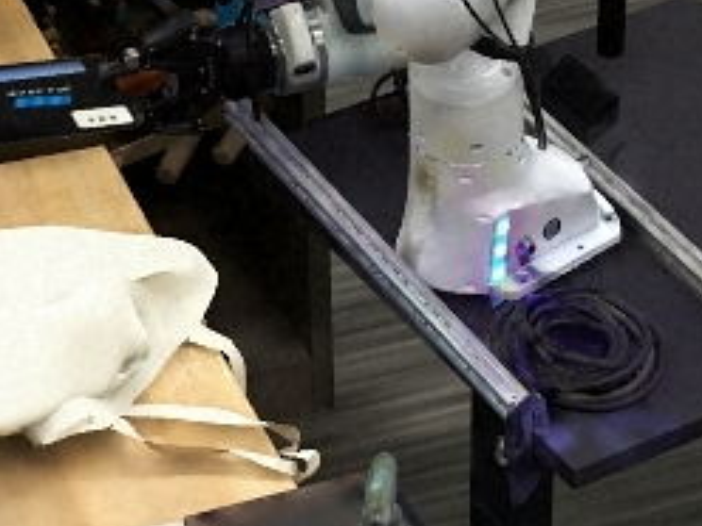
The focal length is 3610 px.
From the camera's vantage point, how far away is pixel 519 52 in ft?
11.006

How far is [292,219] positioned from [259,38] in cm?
112.7

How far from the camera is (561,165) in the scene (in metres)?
3.511

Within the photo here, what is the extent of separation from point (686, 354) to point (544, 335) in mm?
136

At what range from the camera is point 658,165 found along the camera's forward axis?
367.6 centimetres

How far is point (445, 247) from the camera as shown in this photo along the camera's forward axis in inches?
136.79

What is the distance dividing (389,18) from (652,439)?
461 mm

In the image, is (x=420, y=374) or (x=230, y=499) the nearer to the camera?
(x=230, y=499)

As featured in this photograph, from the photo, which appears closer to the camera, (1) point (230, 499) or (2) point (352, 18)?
(1) point (230, 499)

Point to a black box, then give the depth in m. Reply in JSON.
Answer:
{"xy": [1, 117], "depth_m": 3.557}

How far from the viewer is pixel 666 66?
150.41 inches

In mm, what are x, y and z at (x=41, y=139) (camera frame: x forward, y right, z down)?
(3532, -302, -120)

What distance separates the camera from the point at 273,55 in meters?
3.623

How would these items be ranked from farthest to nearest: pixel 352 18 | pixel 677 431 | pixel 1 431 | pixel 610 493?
pixel 610 493 > pixel 352 18 > pixel 677 431 > pixel 1 431

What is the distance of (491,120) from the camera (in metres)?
3.392

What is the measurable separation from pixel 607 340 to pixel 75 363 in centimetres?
56.3

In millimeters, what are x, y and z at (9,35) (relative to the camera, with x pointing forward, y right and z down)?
(3723, -350, -234)

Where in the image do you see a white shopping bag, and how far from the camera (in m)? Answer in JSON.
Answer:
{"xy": [24, 357], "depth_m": 3.148}

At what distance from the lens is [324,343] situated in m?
4.792
